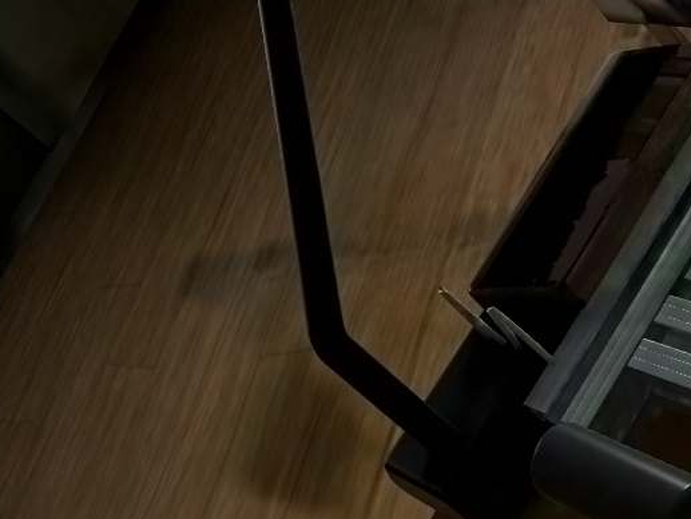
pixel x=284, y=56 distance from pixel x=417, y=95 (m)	1.58
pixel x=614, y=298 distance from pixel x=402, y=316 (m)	1.27
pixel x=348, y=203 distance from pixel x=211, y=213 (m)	0.34
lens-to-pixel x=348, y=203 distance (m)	2.09
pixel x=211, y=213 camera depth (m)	2.32
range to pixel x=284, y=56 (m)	0.58
